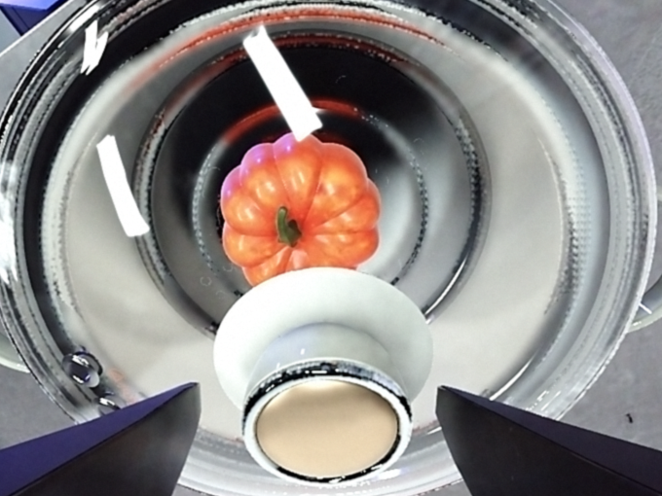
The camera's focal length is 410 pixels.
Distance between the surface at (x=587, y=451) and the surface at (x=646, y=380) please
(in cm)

Just about 38.8 cm.

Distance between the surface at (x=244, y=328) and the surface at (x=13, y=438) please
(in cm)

Just about 39.5 cm.

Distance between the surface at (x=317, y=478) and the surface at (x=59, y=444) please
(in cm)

Just about 7.4 cm.

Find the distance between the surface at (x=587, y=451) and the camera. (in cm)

6.9 cm from the camera.

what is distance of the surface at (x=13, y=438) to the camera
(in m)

It's roughly 0.360 m from the lens.

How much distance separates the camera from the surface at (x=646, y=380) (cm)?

Depth: 37.2 cm.

